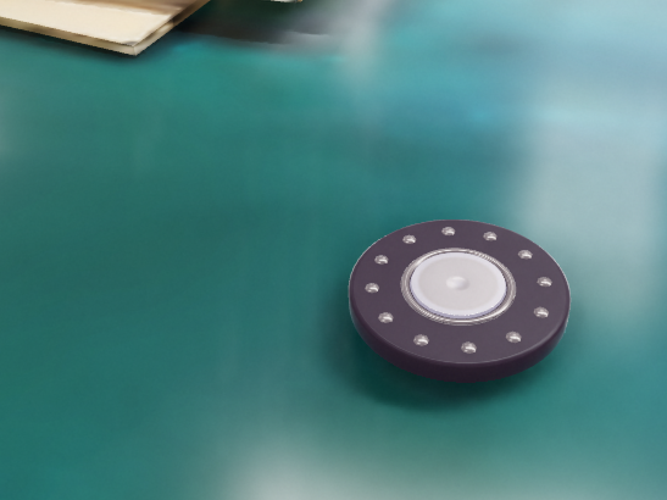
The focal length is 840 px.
(1) What distance is the black disc at pixel column 502, row 307 from the camera at? Measure in inches.
Solution: 6.2in
(2) What's the as-the-crow-flies distance from the black disc at pixel column 502, row 307 to the surface at column 78, row 11? Measure in inches.
Solution: 7.6in
(3) What distance is the surface at column 512, row 242 from the camera at? Measure in inches.
Solution: 6.7in
(4) How do the surface at column 423, row 228 and the surface at column 470, row 354 compare, which is closer to the camera?
Solution: the surface at column 470, row 354
(5) Can you tell how far the surface at column 506, row 233 is from the camera? Measure in inches.
Solution: 6.8in
(6) what is distance of the surface at column 78, row 11 to the camera
Measure in inches.
Solution: 11.0in
(7) What's the distance from my viewpoint to the surface at column 467, row 234? Measure in inches.
Solution: 6.8in
